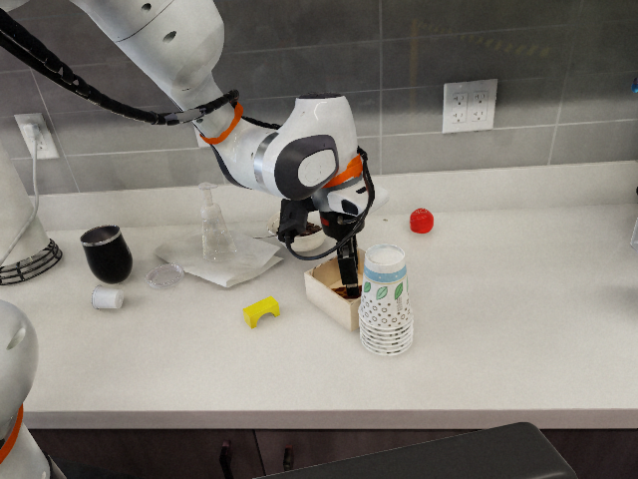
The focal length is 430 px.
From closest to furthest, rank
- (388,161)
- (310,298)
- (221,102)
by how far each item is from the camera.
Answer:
1. (221,102)
2. (310,298)
3. (388,161)

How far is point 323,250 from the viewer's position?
1.003 meters

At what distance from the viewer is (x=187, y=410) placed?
0.653 m

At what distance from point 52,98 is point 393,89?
0.803 m

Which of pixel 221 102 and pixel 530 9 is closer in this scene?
pixel 221 102

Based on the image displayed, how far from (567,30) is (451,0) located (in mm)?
252

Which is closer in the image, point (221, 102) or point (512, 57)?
point (221, 102)

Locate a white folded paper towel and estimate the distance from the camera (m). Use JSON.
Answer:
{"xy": [256, 260], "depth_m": 0.975}

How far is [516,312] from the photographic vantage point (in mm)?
773

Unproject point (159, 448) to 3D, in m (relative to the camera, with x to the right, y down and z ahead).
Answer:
(-0.269, 0.353, 0.732)

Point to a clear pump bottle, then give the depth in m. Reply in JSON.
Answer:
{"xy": [214, 241], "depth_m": 0.967}

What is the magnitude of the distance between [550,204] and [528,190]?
72mm

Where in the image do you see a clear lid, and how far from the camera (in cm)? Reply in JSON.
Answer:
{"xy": [171, 269], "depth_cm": 98.3}

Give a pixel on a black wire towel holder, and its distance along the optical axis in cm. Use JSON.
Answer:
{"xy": [8, 270], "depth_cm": 97.8}

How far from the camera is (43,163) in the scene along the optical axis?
3.676ft

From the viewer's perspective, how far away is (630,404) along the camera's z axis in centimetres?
59.8

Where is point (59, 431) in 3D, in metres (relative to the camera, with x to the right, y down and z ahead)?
(-0.434, 0.321, 0.724)

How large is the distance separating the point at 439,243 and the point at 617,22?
572mm

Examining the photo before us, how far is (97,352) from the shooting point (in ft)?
2.549

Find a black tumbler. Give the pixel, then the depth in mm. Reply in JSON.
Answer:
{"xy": [103, 255], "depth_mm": 903}

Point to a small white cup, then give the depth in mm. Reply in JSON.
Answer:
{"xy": [113, 296], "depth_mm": 858}

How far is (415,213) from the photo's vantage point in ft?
3.360

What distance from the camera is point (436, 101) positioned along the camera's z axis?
3.227ft
